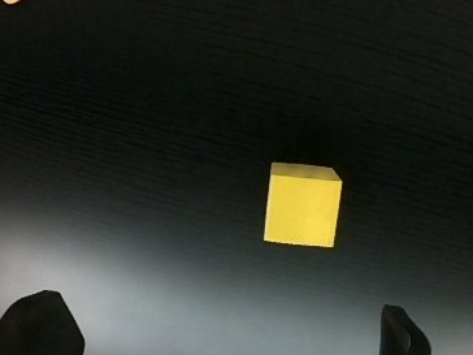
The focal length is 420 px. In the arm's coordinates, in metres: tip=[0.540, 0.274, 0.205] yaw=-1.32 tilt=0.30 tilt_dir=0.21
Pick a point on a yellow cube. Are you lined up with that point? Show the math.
Yellow cube: pixel (290, 185)
Where the gripper would land: (259, 191)
Offset right in the image: about 0.017 m
Offset up in the image: about 0.012 m
Image right, in the arm's axes = (cos(yaw), sin(yaw)) = (cos(-1.32), sin(-1.32)) = (0.248, -0.969)
Image up, in the arm's axes = (-sin(yaw), cos(yaw)) = (0.969, 0.248)
Move = offset right * image right + offset up * image up = 0.017 * (0.248, -0.969) + 0.012 * (0.969, 0.248) = (0.016, -0.013) m
New position = tip + move = (0.540, 0.274) + (0.016, -0.013) = (0.556, 0.261) m
Length of the move = sqrt(0.016^2 + (-0.013)^2) = 0.021 m
Lined up (within 0.02 m)? 0.021 >= 0.02, so no
